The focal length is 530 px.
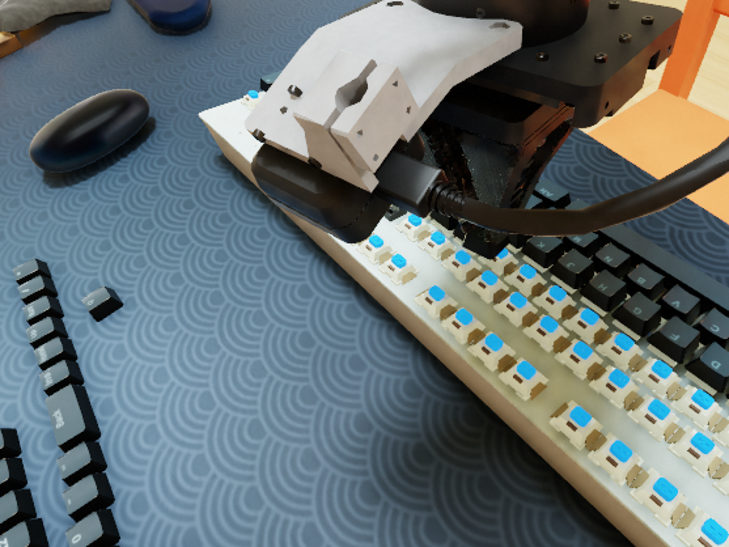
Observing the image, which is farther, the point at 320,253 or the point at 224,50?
the point at 224,50

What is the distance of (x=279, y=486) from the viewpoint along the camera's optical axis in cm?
26.1

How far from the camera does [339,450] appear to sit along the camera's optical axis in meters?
0.27

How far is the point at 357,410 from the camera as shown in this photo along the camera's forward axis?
277 mm

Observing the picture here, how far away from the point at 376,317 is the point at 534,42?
18.4 cm

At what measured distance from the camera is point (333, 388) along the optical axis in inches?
11.28

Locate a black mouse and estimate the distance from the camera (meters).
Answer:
[126,115], 0.422 meters

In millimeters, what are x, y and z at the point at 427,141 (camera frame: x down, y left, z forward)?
(-49, -24, 198)

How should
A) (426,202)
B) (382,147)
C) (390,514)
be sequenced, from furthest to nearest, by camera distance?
(390,514) > (426,202) > (382,147)

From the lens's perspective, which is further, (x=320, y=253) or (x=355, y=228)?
(x=320, y=253)

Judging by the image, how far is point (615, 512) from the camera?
21.6cm

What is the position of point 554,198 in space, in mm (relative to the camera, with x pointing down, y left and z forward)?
(-44, -110, 302)

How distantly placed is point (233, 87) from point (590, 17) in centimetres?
36.6

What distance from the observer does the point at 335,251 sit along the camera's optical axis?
1.050 feet

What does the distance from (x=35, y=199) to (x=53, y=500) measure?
0.783 feet

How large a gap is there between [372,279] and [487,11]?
0.16 meters

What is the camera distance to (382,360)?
292 millimetres

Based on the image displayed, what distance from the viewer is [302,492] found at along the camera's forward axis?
257mm
